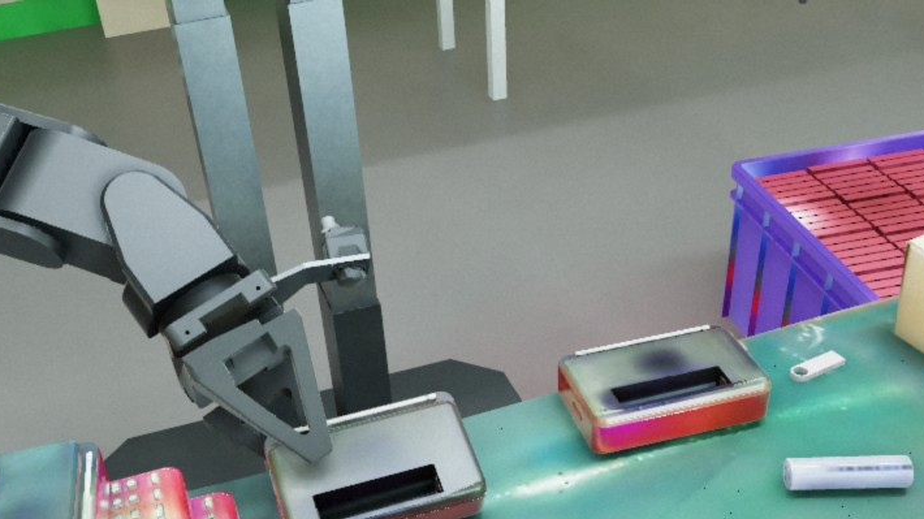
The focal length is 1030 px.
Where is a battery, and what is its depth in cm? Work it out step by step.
Pixel: (898, 465)
Endpoints: (783, 474), (913, 470)
Apparent size = √((913 - 783)² + (474 - 470)²) = 130 px
Actual size ≈ 6.8 cm
Depth = focal length · actual size / apparent size = 1030 · 6.8 / 130 = 53.9 cm
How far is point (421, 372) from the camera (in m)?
1.52
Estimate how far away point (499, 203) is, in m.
2.43
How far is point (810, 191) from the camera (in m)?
1.77
